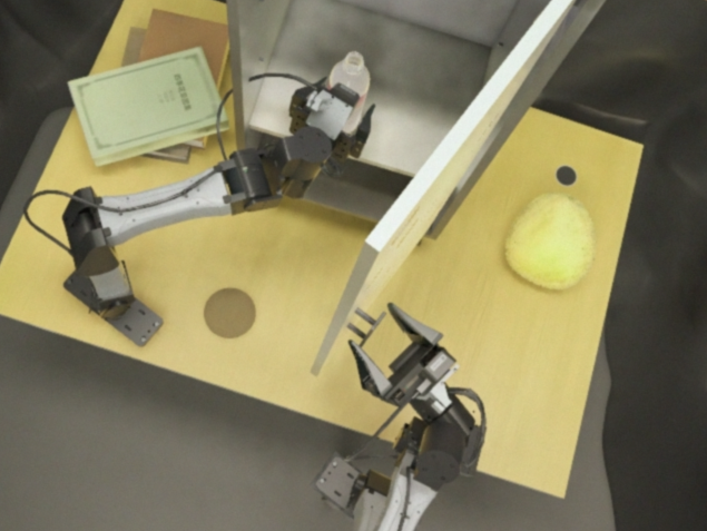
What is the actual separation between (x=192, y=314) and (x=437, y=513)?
3.505 ft

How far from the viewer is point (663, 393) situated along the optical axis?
208.7 centimetres

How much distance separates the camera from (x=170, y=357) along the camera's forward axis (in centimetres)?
152.6

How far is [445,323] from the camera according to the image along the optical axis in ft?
5.279

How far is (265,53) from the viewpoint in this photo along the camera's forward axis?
1.279 m

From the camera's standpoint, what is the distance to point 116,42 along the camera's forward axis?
5.561 ft

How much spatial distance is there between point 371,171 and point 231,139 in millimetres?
330

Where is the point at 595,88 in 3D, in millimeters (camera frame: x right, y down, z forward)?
(548, -401, 1809)

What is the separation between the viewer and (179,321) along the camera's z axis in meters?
1.548

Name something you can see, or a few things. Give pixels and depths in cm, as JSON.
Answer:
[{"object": "green book", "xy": [139, 117], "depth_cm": 152.5}, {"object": "coaster", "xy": [236, 308], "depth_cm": 156.4}, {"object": "yellow plush", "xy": [539, 229], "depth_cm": 156.4}]

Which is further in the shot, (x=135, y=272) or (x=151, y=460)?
(x=151, y=460)

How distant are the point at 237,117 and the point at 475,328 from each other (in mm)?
672

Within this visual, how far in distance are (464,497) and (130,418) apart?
0.977m

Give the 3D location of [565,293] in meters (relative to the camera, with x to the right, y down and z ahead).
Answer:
(0.442, 0.059, 1.657)

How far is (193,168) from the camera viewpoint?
5.372 ft

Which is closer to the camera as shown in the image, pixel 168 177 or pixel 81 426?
pixel 168 177

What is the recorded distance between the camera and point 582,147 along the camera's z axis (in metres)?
1.755

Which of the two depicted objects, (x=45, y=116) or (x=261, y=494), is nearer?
(x=261, y=494)
